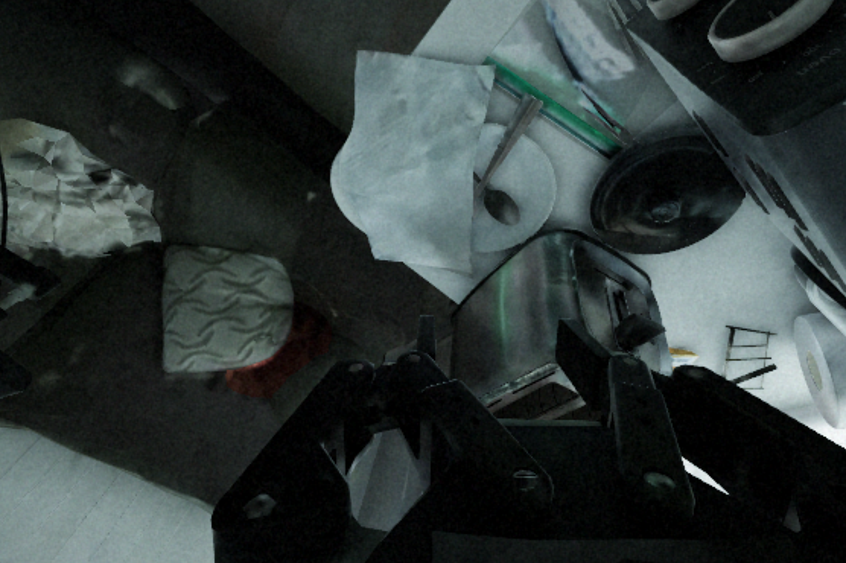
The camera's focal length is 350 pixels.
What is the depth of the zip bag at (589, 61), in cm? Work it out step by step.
True size ~ 16.4 cm
Edge pixels: (522, 11), (660, 114)
Size in pixels = sqrt((660 - 522)**2 + (114 - 11)**2) = 172 px
Depth = focal length * true size / size in pixels = 350 * 16.4 / 172 = 33.4 cm
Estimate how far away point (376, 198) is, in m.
0.429
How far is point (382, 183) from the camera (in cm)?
41.2
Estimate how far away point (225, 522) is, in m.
0.061
